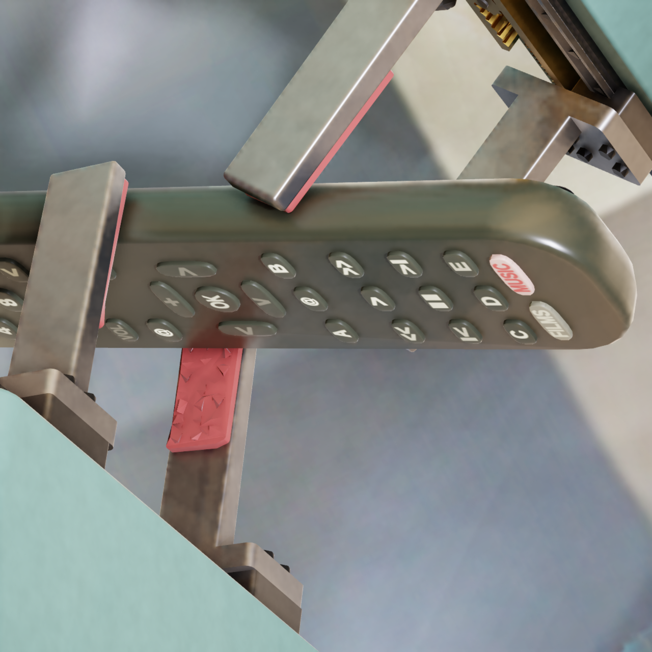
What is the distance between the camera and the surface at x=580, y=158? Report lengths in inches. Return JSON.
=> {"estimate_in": 25.1}
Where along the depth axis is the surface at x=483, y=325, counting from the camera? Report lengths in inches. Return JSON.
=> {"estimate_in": 22.9}
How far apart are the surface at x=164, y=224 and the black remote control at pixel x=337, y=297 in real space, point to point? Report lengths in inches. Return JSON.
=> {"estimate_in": 1.7}
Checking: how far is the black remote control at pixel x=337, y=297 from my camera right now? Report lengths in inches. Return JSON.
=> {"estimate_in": 23.2}
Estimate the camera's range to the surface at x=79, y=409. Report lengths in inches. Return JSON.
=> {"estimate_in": 21.6}
